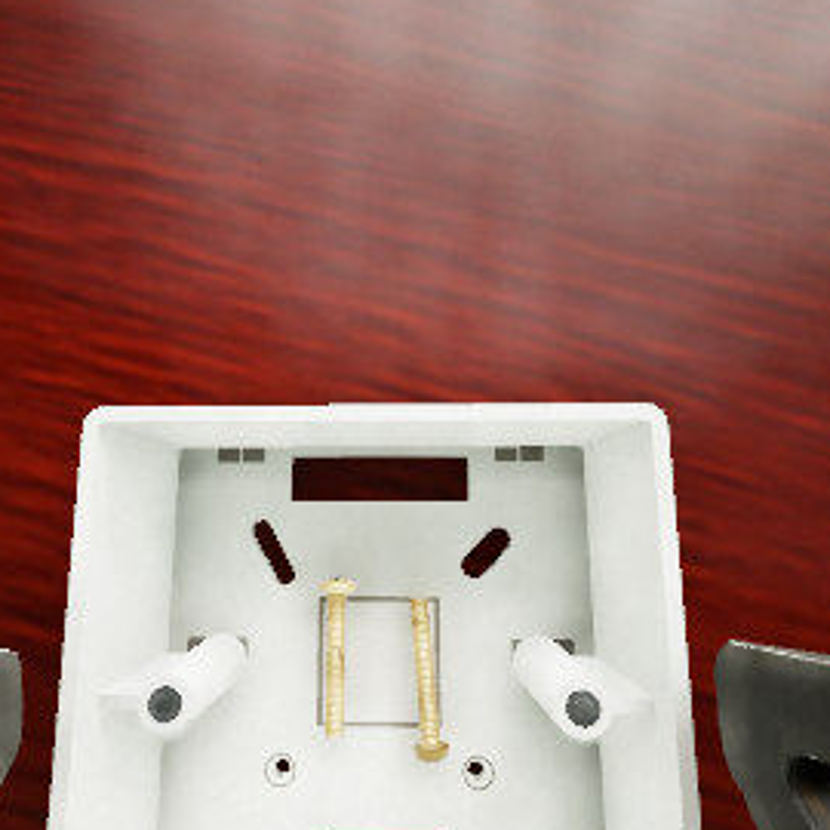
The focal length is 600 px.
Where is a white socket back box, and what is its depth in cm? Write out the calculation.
Pixel: (564, 668)
Opposite edges: (56, 753), (694, 753)
Span in pixels = 694 - 56 = 638 px
Real span ≈ 8.9 cm
Distance from the camera = focal length × real span / span in pixels = 600 × 8.9 / 638 = 8.4 cm
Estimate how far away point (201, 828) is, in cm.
11.0
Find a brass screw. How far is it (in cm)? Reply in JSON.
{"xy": [425, 656], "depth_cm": 10.9}
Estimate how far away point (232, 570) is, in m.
0.12
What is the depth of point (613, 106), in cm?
13.5
